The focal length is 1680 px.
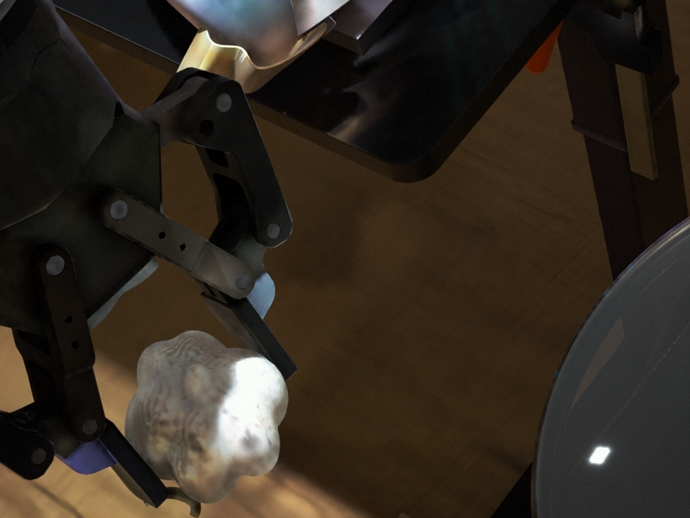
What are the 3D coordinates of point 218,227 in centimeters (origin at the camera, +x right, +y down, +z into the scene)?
(-4.2, -1.0, 55.9)

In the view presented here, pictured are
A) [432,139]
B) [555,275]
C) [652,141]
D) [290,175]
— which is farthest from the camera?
[290,175]

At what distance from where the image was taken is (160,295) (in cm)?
197.3

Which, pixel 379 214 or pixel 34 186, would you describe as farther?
pixel 379 214

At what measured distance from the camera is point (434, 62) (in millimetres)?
1017

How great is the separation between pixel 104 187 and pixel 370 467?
1.289m

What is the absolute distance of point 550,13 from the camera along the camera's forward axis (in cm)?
102.0

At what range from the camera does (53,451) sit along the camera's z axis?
52.0 centimetres

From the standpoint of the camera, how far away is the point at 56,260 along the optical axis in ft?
1.642

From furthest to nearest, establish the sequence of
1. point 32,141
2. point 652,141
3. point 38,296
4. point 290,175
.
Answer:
point 290,175 → point 652,141 → point 38,296 → point 32,141

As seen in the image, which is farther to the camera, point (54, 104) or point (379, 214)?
point (379, 214)

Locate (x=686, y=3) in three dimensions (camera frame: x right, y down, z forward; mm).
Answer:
(414, -310, 2041)

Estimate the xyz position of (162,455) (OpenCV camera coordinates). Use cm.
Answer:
(-5.9, 6.4, 54.9)

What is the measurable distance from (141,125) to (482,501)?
1.255 metres

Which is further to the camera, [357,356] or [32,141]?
[357,356]

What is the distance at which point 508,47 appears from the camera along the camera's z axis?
1009 millimetres

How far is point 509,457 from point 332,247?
35.6cm

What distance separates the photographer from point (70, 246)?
508mm

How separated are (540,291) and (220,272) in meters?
1.333

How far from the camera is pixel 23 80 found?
0.459 meters

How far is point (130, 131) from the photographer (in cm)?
51.1

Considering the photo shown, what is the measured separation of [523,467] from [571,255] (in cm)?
26.6

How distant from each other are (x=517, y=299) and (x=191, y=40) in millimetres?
846
